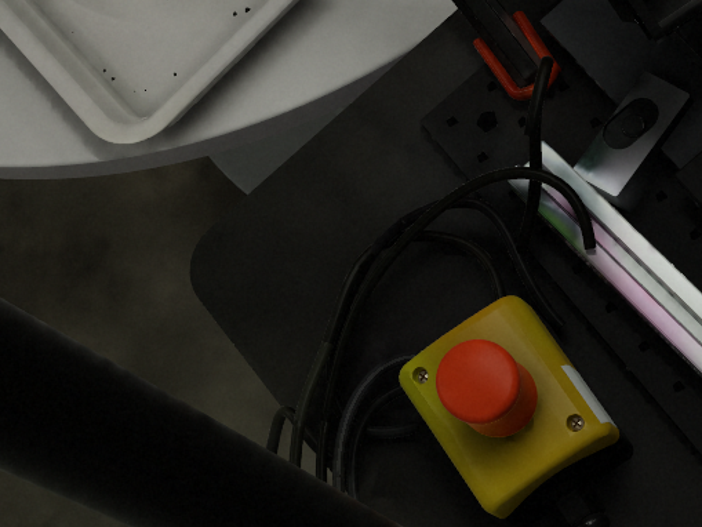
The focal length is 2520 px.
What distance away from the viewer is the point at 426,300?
4.011 feet

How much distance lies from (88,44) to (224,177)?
771mm

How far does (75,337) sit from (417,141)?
3.557ft

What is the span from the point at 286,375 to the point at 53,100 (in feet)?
1.161

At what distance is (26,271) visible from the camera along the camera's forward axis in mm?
2327

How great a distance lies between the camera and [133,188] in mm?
2312

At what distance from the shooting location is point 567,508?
1139mm

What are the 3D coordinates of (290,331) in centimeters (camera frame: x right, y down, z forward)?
(-3.0, 3.4, 124.3)

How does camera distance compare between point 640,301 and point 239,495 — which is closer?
point 239,495

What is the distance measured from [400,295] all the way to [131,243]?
1.092m

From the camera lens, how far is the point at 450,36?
1260 mm

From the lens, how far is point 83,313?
229.2cm

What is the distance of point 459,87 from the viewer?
4.056ft

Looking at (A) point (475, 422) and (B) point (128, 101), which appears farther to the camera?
(B) point (128, 101)

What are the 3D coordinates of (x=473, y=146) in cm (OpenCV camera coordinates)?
(6.0, -5.7, 122.4)

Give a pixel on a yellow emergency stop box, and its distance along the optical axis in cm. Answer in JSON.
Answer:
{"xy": [465, 377], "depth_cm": 109.6}

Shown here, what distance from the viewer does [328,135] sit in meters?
1.268

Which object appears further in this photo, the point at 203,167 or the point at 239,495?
the point at 203,167
